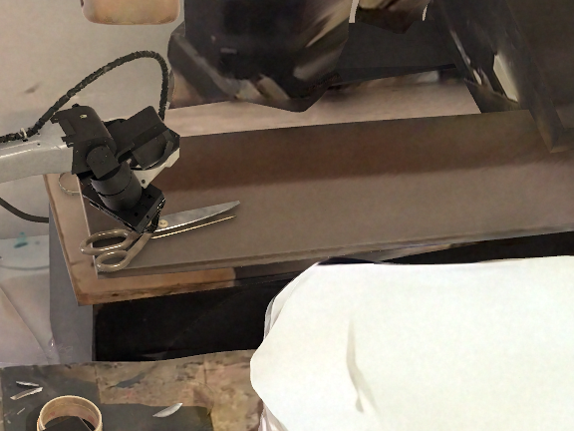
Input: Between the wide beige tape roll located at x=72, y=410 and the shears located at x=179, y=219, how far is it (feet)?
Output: 1 foot
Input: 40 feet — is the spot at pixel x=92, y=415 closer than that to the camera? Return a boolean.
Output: true
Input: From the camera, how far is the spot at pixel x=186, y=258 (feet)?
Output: 14 feet
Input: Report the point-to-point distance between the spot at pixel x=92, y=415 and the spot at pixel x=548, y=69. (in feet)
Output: 3 feet
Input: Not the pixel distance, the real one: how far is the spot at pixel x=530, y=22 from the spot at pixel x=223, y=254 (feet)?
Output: 2 feet
